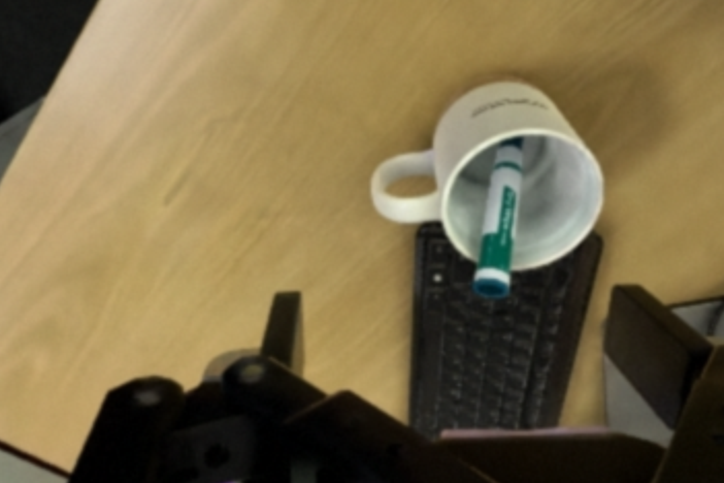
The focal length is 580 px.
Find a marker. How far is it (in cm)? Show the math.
Location: (502, 182)
Opposite edges: (489, 297), (506, 146)
Span in the image = √((506 - 489)² + (297 - 146)²) = 152 px
True span ≈ 9.6 cm
Depth = focal length · true span / span in the image = 580 · 9.6 / 152 = 36.6 cm
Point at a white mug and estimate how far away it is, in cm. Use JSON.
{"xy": [477, 122], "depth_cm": 32.3}
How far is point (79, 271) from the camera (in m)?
0.49
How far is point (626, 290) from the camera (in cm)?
15.3
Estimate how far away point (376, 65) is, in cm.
39.0
